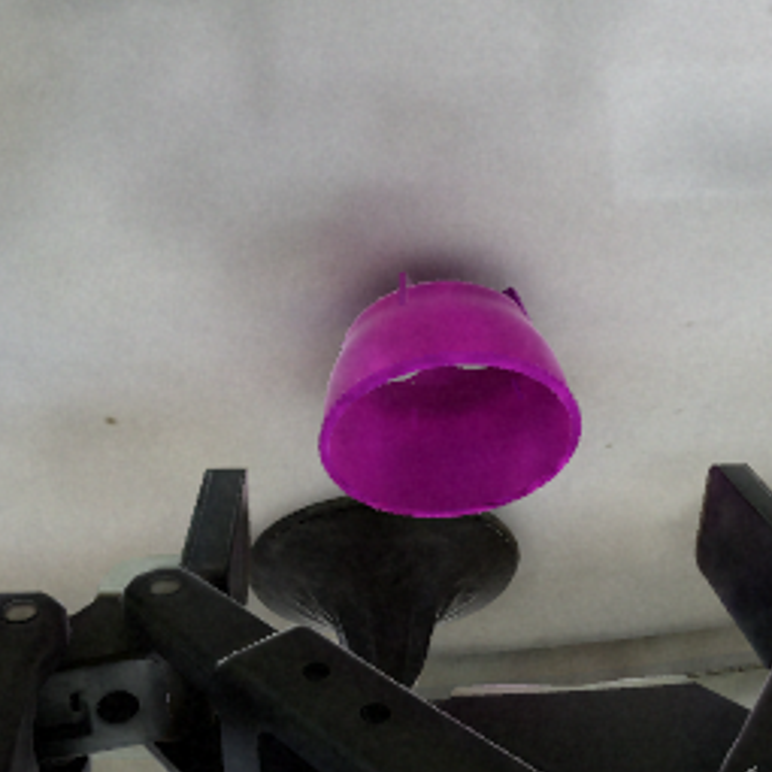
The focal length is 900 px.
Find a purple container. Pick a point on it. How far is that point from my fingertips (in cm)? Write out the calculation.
Where the fingertips would meet: pixel (473, 485), depth ~ 17.1 cm
Purple container: pixel (410, 443), depth ~ 23.2 cm
Ahead = object depth - fingertip depth = 23.2 - 17.1 = 6.1 cm
Right of the fingertips ~ -0.5 cm
Down from the fingertips ~ -0.7 cm
Distance = sqrt(ahead**2 + right**2 + down**2) = sqrt(6.1**2 + (-0.5)**2 + (-0.7)**2) = 6.2 cm
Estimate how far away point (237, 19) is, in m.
0.15
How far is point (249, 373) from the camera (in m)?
0.23
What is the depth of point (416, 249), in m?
0.20
